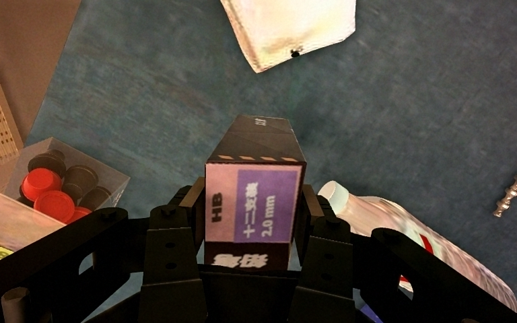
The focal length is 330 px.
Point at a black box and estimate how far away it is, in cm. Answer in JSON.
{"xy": [268, 200], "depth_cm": 13.4}
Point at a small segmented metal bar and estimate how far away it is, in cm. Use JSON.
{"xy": [502, 204], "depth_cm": 34.1}
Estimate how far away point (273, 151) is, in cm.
14.3
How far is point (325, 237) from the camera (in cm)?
10.5
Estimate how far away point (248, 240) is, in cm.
14.0
